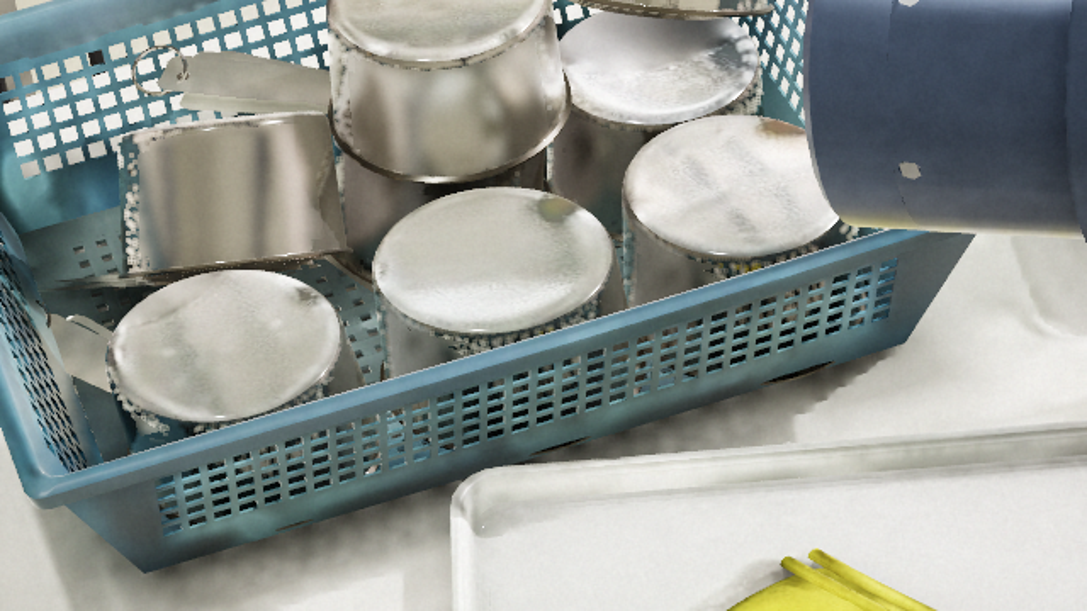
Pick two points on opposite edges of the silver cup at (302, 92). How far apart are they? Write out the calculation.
Physical size ≈ 16.1 cm
Edges: (142, 92), (570, 92)
Size in the image = 570 − 142 = 428 px
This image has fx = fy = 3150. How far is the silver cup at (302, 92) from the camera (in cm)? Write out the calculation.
Depth = focal length × physical size / size in the image = 3150 × 16.1 / 428 = 118.5 cm
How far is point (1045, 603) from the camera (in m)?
1.011
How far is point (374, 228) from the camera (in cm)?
113.2
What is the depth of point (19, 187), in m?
1.174
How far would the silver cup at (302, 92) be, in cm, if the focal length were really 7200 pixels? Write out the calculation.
Depth = focal length × physical size / size in the image = 7200 × 16.1 / 428 = 270.8 cm
